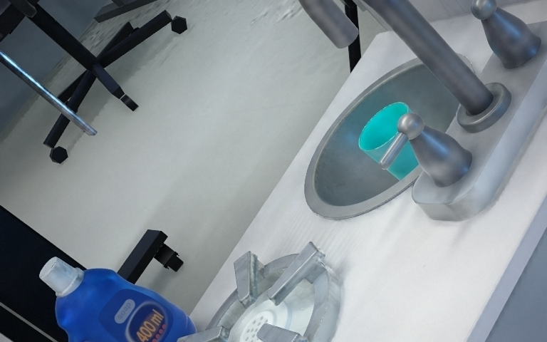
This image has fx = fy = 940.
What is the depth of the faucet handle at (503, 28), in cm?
59.4
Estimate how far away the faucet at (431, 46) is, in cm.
55.8
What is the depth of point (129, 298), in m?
0.684
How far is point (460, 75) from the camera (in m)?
0.588
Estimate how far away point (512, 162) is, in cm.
58.3
